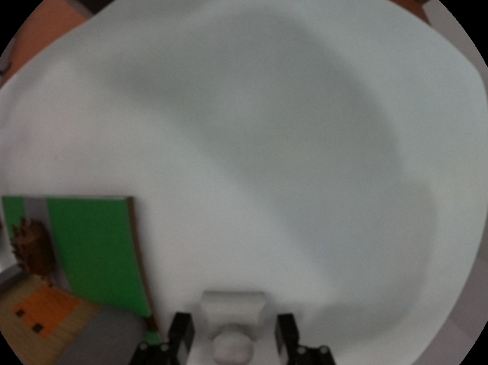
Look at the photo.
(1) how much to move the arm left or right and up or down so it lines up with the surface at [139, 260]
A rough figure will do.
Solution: left: 5cm / up: 4cm
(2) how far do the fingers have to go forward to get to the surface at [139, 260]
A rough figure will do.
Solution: 1cm
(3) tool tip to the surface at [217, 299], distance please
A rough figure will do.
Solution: 2cm
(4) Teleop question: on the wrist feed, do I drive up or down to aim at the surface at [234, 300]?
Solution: up
